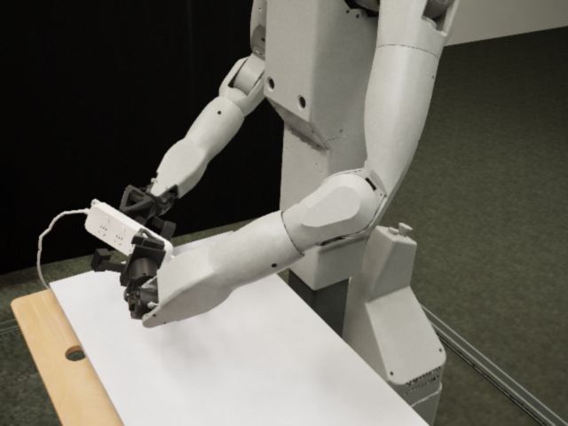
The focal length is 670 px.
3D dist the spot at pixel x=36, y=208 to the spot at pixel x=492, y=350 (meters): 1.8
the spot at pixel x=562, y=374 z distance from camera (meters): 2.3
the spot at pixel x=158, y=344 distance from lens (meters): 1.4
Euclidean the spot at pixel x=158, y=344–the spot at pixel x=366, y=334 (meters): 0.6
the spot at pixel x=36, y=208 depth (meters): 2.6
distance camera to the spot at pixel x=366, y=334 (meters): 1.9
